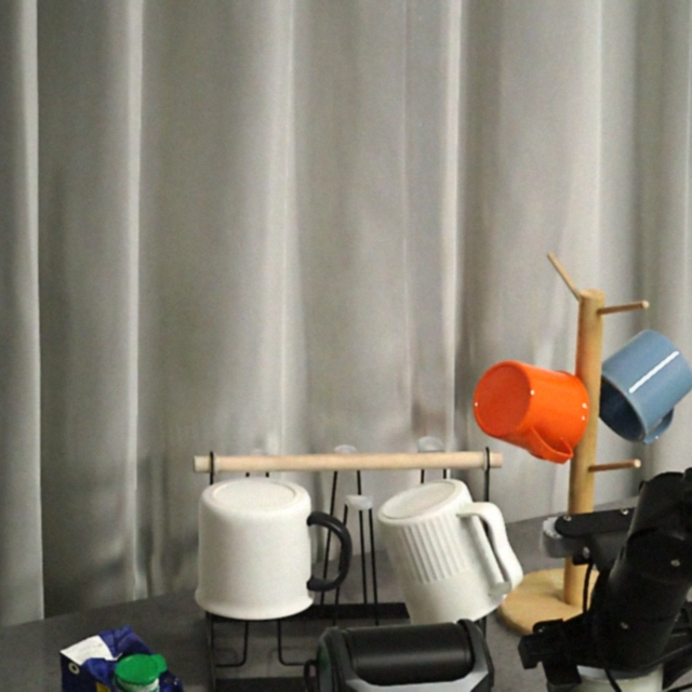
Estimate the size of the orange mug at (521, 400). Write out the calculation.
Actual span: about 9.4 cm
Endpoints: (479, 381), (584, 429)
Span in pixels = sqrt((584 - 479)^2 + (429 - 381)^2) = 115 px
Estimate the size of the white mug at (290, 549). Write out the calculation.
Actual span: about 12.0 cm
Endpoints: (199, 545), (352, 552)
Span in pixels = sqrt((352 - 199)^2 + (552 - 545)^2) = 153 px
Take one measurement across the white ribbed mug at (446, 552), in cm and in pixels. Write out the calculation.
Actual span: about 9.6 cm
Endpoints: (393, 570), (504, 533)
Span in pixels = sqrt((504 - 393)^2 + (570 - 533)^2) = 117 px
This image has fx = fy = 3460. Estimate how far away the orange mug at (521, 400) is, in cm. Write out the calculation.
Depth = focal length * actual span / span in pixels = 3460 * 9.4 / 115 = 282.8 cm
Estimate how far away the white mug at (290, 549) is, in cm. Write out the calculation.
Depth = focal length * actual span / span in pixels = 3460 * 12.0 / 153 = 271.4 cm
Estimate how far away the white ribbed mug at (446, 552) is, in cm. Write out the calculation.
Depth = focal length * actual span / span in pixels = 3460 * 9.6 / 117 = 283.9 cm
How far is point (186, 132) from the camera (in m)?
2.82
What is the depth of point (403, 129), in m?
2.86
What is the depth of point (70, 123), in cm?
274.1
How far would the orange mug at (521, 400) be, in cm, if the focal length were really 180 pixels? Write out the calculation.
Depth = focal length * actual span / span in pixels = 180 * 9.4 / 115 = 14.7 cm
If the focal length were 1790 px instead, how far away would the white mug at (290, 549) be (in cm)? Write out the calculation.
Depth = focal length * actual span / span in pixels = 1790 * 12.0 / 153 = 140.4 cm
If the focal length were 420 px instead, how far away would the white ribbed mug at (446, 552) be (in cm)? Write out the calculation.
Depth = focal length * actual span / span in pixels = 420 * 9.6 / 117 = 34.5 cm
